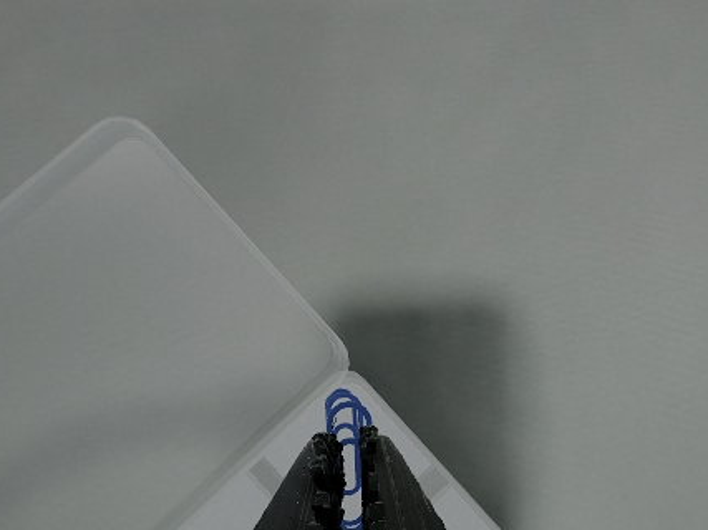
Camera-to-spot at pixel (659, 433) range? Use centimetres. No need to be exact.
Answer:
13 cm
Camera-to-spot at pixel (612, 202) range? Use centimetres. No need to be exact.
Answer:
14 cm
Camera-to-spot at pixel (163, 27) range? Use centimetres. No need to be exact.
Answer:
14 cm
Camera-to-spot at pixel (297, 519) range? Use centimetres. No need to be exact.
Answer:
7 cm
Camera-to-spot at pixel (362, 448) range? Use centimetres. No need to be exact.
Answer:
9 cm
